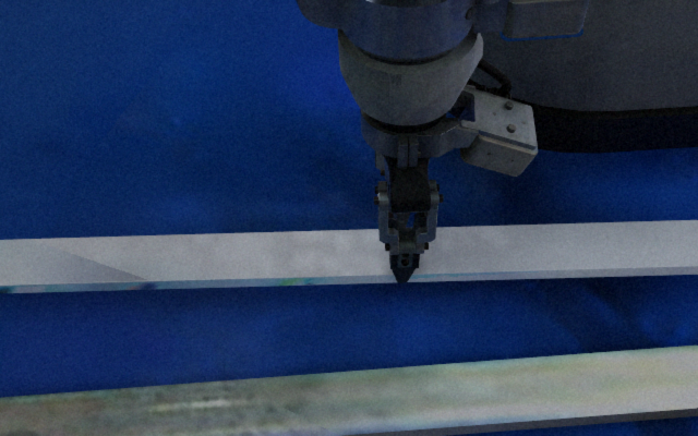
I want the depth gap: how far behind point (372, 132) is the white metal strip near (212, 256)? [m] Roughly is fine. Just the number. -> 0.13
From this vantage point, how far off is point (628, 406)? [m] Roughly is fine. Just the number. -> 0.52
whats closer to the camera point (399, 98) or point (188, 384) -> point (399, 98)
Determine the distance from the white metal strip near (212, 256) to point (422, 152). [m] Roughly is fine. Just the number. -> 0.21
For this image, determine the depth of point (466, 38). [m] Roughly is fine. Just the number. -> 0.38
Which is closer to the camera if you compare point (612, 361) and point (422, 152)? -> point (422, 152)
